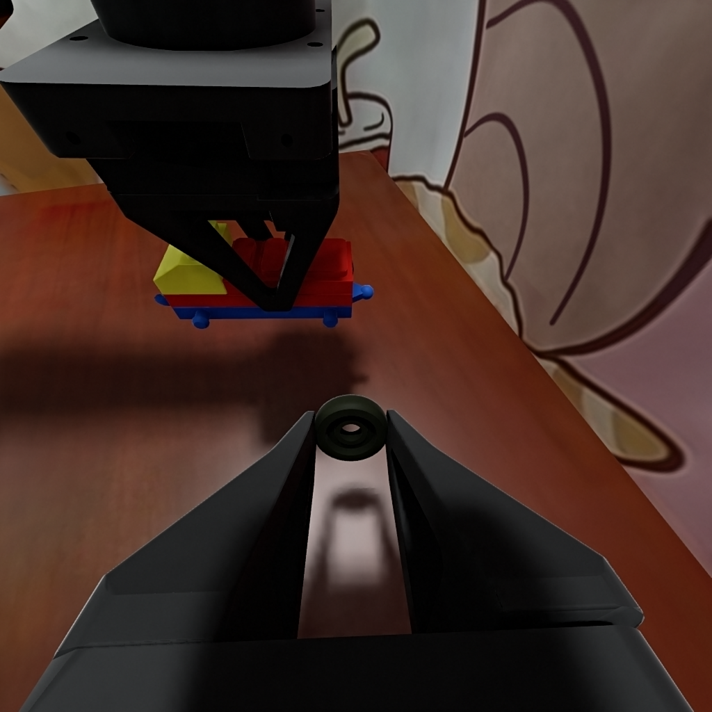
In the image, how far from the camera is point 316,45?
0.255 ft

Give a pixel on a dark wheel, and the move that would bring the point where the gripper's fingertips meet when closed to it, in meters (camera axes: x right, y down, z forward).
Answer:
[328, 434], offset (-0.008, 0.004, -0.003)

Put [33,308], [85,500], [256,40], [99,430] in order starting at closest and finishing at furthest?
[256,40] → [85,500] → [99,430] → [33,308]

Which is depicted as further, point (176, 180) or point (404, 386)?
point (404, 386)

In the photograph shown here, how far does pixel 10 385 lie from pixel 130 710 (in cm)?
33.5

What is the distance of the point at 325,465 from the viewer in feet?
0.718

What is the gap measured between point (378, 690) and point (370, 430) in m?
0.082

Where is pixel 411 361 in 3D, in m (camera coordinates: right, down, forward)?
(0.050, 0.005, 0.270)

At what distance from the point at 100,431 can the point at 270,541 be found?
0.248 metres

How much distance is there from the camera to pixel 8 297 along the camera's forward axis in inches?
11.68

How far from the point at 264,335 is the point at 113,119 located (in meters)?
0.224

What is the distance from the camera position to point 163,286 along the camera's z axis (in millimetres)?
146

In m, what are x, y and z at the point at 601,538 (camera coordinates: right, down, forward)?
(0.162, 0.120, 0.199)

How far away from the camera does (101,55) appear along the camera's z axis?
6.7 centimetres

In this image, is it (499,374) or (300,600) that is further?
(499,374)

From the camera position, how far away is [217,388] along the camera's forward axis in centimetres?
25.0

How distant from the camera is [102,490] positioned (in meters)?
0.205

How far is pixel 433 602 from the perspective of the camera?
0.080 meters
